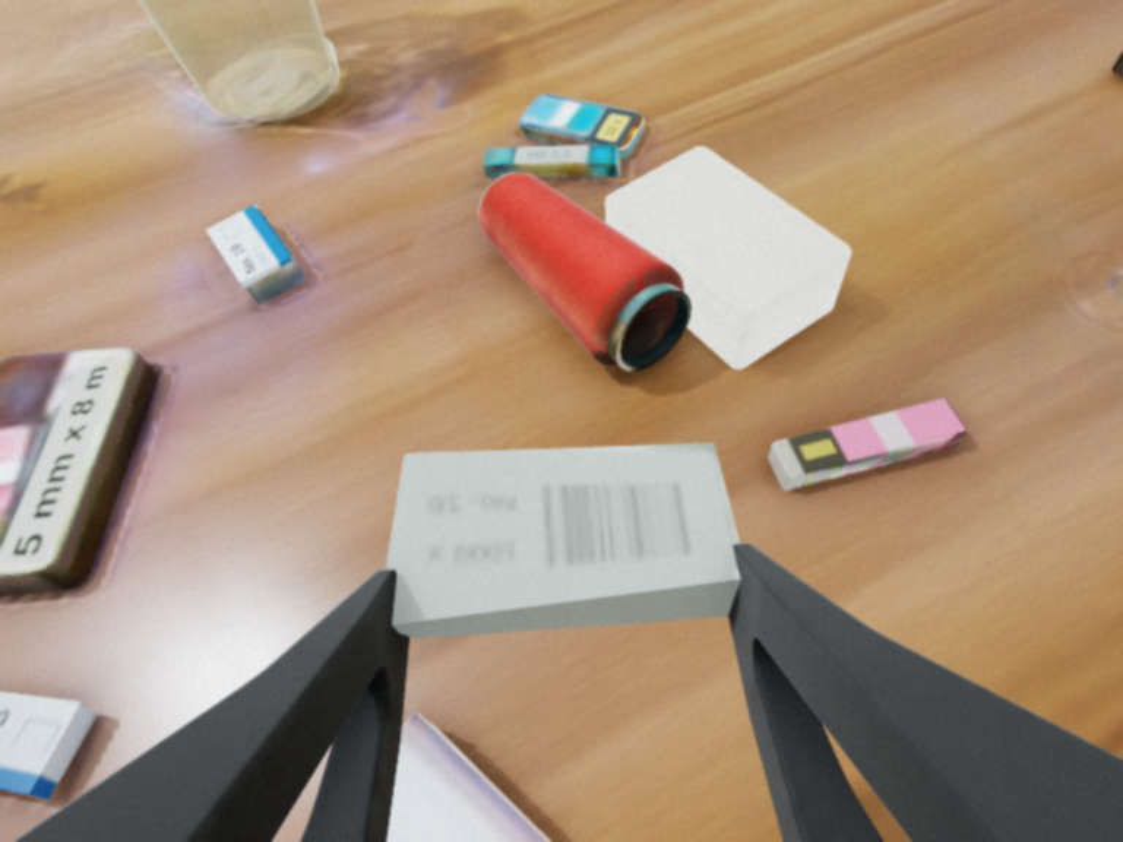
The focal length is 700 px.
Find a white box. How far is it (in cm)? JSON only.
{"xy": [755, 243], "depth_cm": 30.5}
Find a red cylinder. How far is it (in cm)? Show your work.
Position in the image: (588, 290)
Edges: (551, 311), (609, 225)
Apparent span = sqrt((609 - 551)**2 + (311 - 225)**2) = 104 px
Actual span ~ 4.6 cm
Distance = focal length * actual span / apparent span = 700 * 4.6 / 104 = 31.0 cm
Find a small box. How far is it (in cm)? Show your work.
Position in the image: (540, 506)
Edges: (389, 547), (736, 529)
Apparent span = sqrt((736 - 389)**2 + (547 - 529)**2) = 347 px
Actual span ~ 5.6 cm
Distance = focal length * actual span / apparent span = 700 * 5.6 / 347 = 11.3 cm
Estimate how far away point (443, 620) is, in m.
0.107
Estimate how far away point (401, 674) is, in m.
0.109
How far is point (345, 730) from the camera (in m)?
0.099
